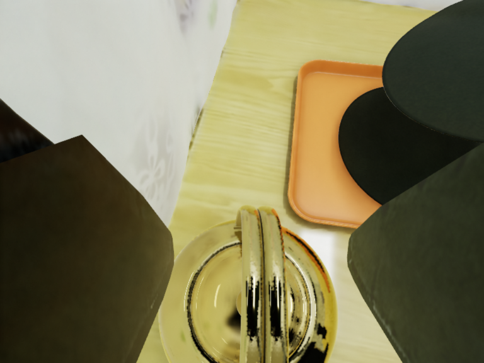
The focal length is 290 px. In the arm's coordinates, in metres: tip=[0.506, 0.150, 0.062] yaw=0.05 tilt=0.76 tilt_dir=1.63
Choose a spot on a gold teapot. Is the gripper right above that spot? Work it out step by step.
Gold teapot: pixel (173, 325)
Spot straight below the gripper: (254, 248)
Error right in the picture: about -0.049 m
Error up in the picture: about -0.031 m
Picture right, in the arm's axes = (cos(yaw), sin(yaw)) = (cos(0.05), sin(0.05)) = (0.999, 0.050)
Picture up, in the arm's axes = (-sin(yaw), cos(yaw)) = (-0.050, 0.999)
Move = error right * picture right + error up * picture up = -0.049 * (0.999, 0.050) + (-0.031) * (-0.050, 0.999) = (-0.047, -0.033) m
New position = tip + move = (0.506, 0.150) + (-0.047, -0.033) = (0.459, 0.117) m
Length of the move = sqrt((-0.047)^2 + (-0.033)^2) = 0.057 m
Lined up (within 0.02 m)? 0.057 >= 0.02, so no
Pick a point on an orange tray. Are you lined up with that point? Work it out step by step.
Orange tray: pixel (329, 99)
Spot straight below the gripper: (254, 248)
Error right in the picture: about 0.102 m
Error up in the picture: about 0.219 m
Picture right, in the arm's axes = (cos(yaw), sin(yaw)) = (cos(0.05), sin(0.05)) = (0.999, 0.050)
Picture up, in the arm's axes = (-sin(yaw), cos(yaw)) = (-0.050, 0.999)
Move = error right * picture right + error up * picture up = 0.102 * (0.999, 0.050) + 0.219 * (-0.050, 0.999) = (0.091, 0.224) m
New position = tip + move = (0.506, 0.150) + (0.091, 0.224) = (0.597, 0.374) m
Length of the move = sqrt(0.091^2 + 0.224^2) = 0.242 m
Lined up (within 0.02 m)? 0.242 >= 0.02, so no
